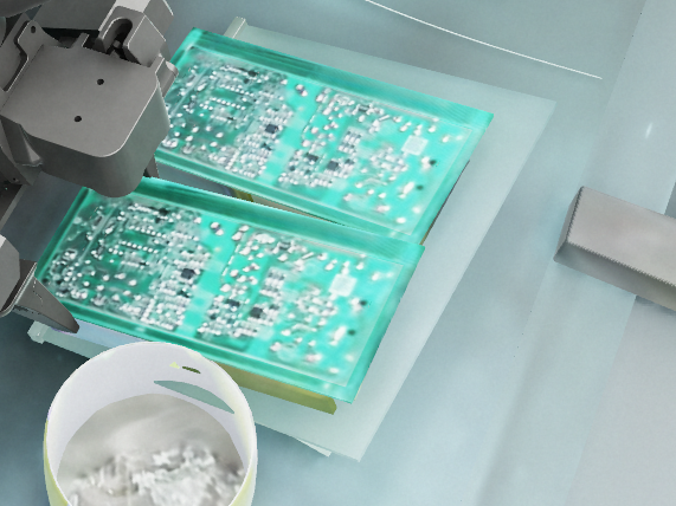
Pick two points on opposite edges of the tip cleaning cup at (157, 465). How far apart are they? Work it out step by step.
Actual span: about 9.3 cm
Edges: (43, 465), (256, 465)
Span in the image = 256 - 43 = 213 px
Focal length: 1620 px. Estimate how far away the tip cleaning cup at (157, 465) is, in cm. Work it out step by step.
Distance from the camera = focal length * actual span / span in the image = 1620 * 9.3 / 213 = 70.7 cm
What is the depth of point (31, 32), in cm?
68.3
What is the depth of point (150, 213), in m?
0.782
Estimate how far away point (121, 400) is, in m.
0.798
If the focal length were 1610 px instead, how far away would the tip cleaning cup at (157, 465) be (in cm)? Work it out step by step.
Distance from the camera = focal length * actual span / span in the image = 1610 * 9.3 / 213 = 70.3 cm
